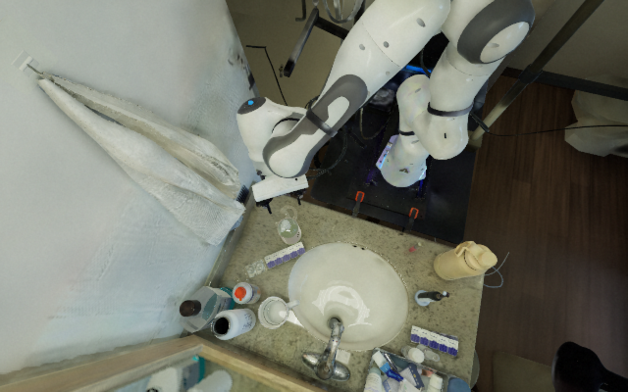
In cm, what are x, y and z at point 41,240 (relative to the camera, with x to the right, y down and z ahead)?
(-37.9, 6.2, 38.7)

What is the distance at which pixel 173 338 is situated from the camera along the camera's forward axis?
0.83 metres

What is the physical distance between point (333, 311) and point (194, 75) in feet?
3.03

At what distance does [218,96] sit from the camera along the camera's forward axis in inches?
26.71

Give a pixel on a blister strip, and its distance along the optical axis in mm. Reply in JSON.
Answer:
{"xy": [281, 256], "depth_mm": 1012}

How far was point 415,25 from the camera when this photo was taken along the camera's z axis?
0.41 meters

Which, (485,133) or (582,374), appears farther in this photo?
(485,133)

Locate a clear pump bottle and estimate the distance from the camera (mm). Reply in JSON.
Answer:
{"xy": [286, 228], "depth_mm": 906}

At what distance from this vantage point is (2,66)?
295 mm

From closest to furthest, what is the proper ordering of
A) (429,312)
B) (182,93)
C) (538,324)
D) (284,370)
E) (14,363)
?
(14,363) → (182,93) → (284,370) → (429,312) → (538,324)

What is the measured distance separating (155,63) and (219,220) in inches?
16.18

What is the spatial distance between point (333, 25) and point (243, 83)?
37.3 cm

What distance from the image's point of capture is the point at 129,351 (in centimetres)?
63.9

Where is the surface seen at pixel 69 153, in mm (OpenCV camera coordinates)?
(-341, -59, 386)

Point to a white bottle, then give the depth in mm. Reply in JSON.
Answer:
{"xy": [231, 319], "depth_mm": 738}

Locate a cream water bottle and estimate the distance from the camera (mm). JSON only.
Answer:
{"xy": [446, 269], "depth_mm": 888}

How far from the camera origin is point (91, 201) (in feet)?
1.45

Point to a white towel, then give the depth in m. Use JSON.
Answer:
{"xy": [117, 126], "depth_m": 0.386}

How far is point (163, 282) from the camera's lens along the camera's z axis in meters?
0.69

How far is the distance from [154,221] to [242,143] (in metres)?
0.38

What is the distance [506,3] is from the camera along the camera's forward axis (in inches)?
15.02

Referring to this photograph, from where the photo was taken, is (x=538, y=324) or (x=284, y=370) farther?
(x=538, y=324)
